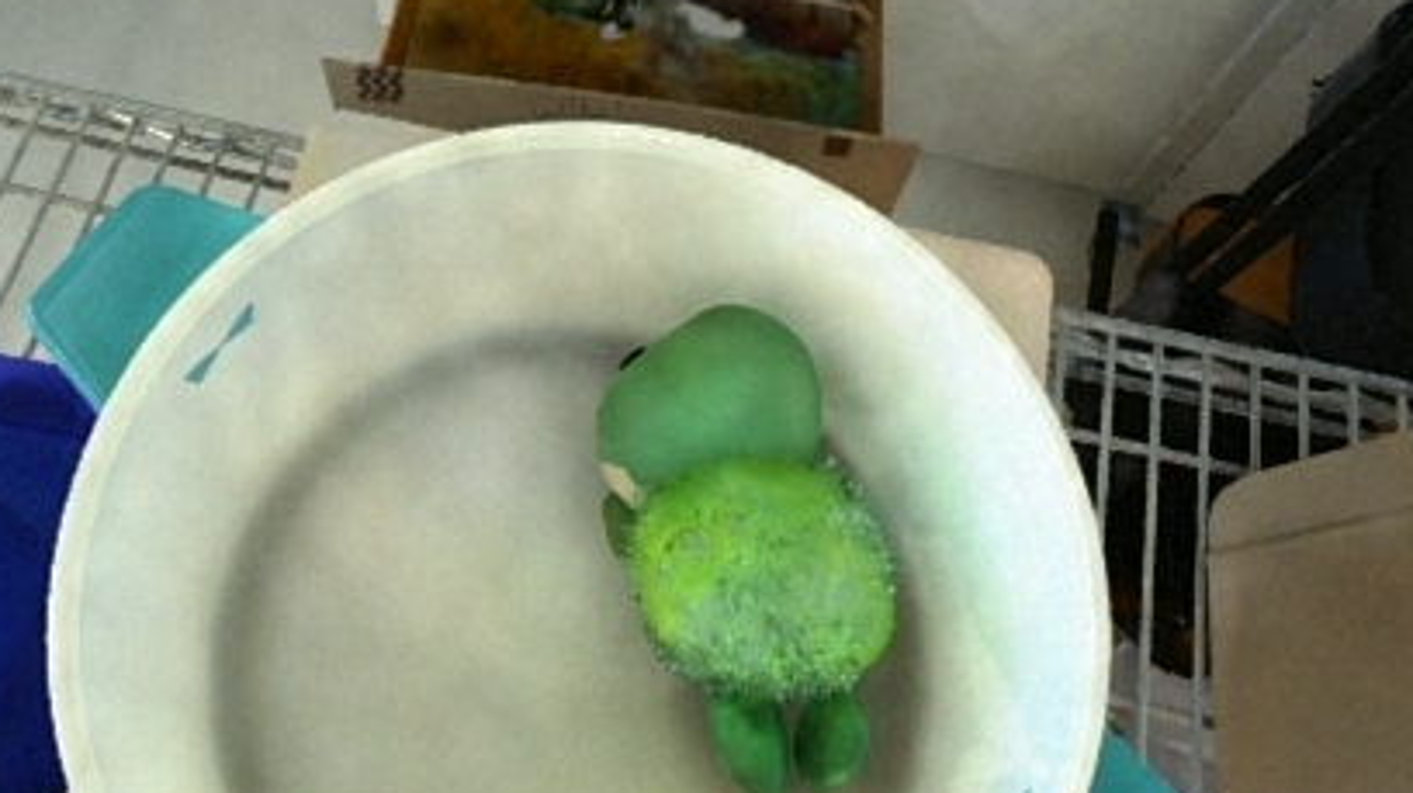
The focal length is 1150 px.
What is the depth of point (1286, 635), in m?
0.399
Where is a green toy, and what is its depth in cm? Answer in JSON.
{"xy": [798, 607], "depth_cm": 16.8}
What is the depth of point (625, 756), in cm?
18.5
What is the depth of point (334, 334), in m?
0.180
